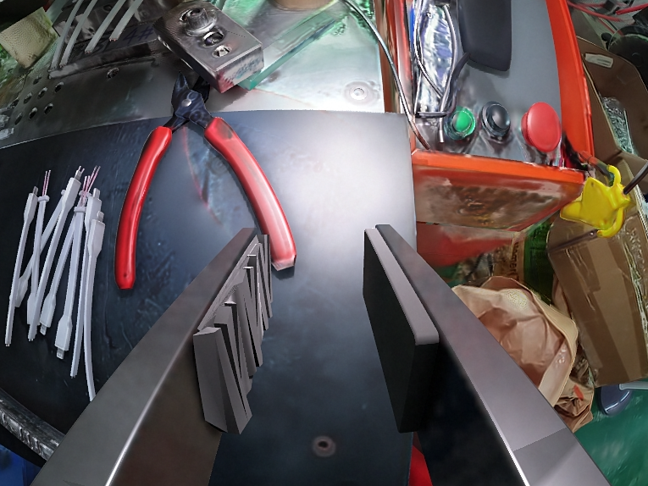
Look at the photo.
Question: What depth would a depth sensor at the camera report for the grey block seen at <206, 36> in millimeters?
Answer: 174 mm.

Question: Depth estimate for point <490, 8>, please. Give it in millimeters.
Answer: 215 mm.

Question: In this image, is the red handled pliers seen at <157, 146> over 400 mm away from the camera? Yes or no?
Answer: No.

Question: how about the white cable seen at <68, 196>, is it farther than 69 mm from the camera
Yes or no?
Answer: Yes.

